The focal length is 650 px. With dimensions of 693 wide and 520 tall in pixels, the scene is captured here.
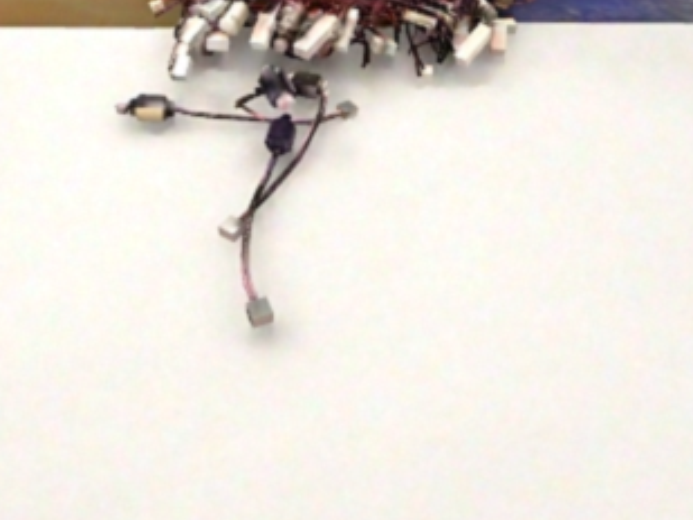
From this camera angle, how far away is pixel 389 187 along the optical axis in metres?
0.150

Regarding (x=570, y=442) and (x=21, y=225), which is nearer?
(x=570, y=442)

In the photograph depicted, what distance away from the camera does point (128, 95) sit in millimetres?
168

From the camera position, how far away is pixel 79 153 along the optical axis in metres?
0.152

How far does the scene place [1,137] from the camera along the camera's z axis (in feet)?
0.506

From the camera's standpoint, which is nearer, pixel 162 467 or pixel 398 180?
pixel 162 467

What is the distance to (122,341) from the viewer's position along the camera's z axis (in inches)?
4.74

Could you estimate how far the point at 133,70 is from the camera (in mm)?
175

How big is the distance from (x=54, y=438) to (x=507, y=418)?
0.074m

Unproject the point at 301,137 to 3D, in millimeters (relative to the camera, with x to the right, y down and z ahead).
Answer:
(-11, -31, 160)

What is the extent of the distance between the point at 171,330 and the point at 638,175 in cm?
11.3

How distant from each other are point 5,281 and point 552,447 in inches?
4.09

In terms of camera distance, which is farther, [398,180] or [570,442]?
[398,180]

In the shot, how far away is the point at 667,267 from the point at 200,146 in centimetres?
10.8

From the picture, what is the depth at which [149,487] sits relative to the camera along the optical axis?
0.105 metres

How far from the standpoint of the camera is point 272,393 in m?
0.115

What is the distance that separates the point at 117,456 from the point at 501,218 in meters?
0.089

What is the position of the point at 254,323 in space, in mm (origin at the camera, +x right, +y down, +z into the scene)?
(-17, 11, 120)

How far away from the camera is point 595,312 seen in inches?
5.10

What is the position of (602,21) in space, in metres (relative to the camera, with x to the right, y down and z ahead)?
(0.086, -0.080, 0.207)

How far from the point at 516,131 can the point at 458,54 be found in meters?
0.029
